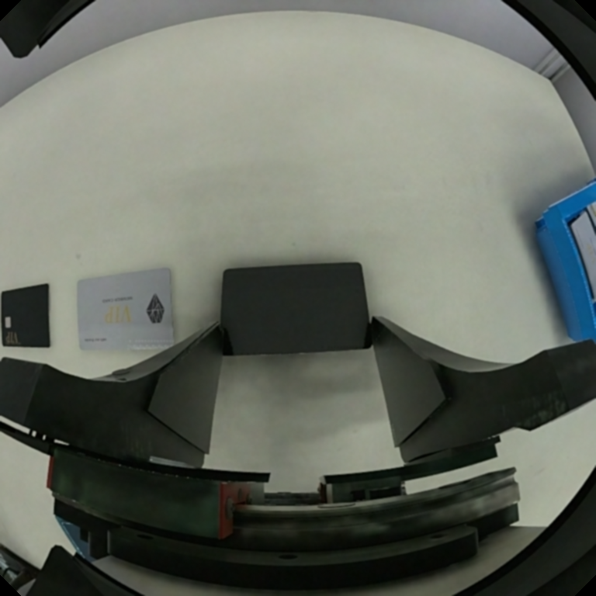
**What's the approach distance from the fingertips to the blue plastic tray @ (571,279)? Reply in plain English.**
0.6 in forward.

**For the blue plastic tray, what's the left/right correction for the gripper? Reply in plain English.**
Best guess: 8.6 in right.

